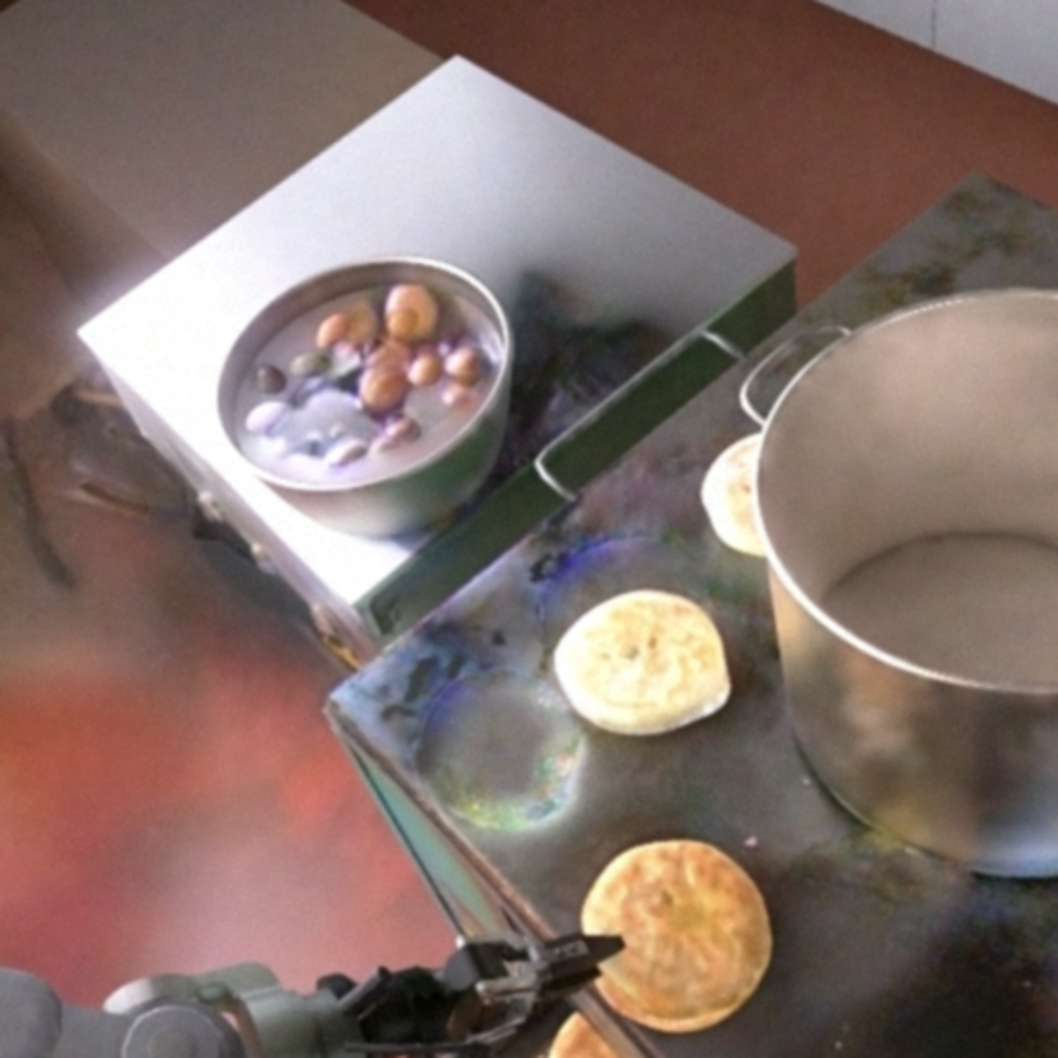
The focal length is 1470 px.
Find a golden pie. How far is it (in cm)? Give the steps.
Position in the image: (683, 937)
Edge pixels: (612, 862), (745, 996)
Apparent span = √((745 − 612)² + (996 − 862)²) = 189 px
Real span ≈ 11.9 cm
Depth = focal length × real span ÷ apparent span = 1470 × 11.9 ÷ 189 = 92.6 cm
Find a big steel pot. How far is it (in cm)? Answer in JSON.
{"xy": [909, 481], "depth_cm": 106.9}
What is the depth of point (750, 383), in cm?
96.7
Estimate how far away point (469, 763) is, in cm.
112.3
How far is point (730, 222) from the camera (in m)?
1.573
